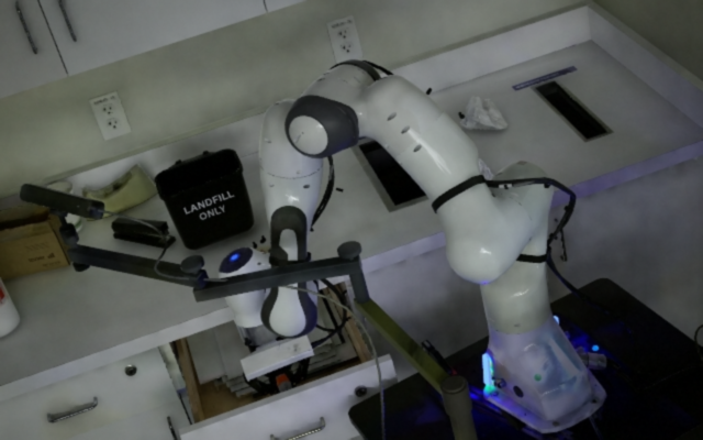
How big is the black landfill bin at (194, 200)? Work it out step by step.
True span: about 19.8 cm
Opposite edges: (192, 157), (222, 240)
Apparent span = sqrt((222 - 192)^2 + (240 - 157)^2) = 88 px
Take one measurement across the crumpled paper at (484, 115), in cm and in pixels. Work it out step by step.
True span: about 6.9 cm
Opposite edges: (484, 100), (484, 129)
Apparent span = 129 - 100 = 29 px
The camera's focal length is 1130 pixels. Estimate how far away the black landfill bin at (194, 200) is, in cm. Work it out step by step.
Depth = focal length * true span / apparent span = 1130 * 19.8 / 88 = 254.2 cm
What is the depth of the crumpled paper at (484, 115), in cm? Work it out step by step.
Depth = focal length * true span / apparent span = 1130 * 6.9 / 29 = 268.9 cm
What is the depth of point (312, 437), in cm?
220.7
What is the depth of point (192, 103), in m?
2.780
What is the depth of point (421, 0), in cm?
280.9
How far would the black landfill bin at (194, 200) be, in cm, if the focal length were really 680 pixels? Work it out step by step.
Depth = focal length * true span / apparent span = 680 * 19.8 / 88 = 153.0 cm
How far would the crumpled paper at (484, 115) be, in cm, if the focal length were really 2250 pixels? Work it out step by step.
Depth = focal length * true span / apparent span = 2250 * 6.9 / 29 = 535.3 cm
